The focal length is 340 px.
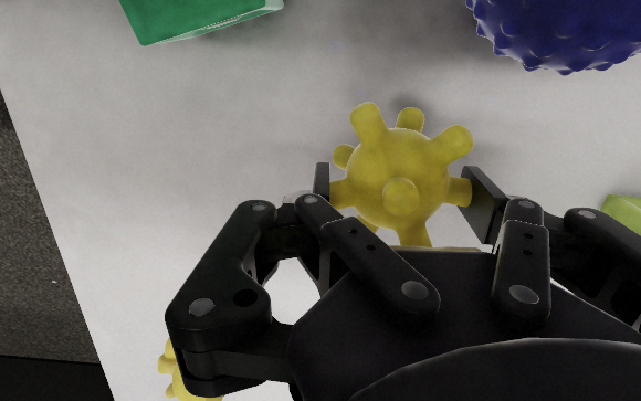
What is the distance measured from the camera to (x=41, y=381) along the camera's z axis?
4.181 feet

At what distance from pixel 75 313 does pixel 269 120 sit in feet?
4.60

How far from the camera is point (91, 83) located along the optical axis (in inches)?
7.80

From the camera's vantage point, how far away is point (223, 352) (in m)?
0.08

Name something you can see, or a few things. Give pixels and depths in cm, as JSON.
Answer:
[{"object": "yellow microbe toy", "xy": [397, 185], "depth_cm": 12.5}]

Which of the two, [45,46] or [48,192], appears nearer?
[45,46]

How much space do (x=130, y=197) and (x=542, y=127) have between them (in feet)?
0.88

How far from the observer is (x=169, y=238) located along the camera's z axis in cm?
25.0

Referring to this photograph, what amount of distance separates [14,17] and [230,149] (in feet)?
0.42

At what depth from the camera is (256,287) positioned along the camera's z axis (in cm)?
8.4

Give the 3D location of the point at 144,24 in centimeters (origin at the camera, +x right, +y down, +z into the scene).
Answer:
(-6.9, -6.9, 13.3)

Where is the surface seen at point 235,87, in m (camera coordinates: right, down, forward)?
(-0.049, -0.065, 0.196)

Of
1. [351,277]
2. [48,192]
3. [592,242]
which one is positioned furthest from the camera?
[48,192]

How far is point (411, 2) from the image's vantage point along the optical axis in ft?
0.56

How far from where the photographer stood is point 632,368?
3.9cm

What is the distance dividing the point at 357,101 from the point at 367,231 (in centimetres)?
11.9

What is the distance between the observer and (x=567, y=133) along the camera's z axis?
19.9 centimetres

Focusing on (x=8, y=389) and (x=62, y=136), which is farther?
(x=8, y=389)
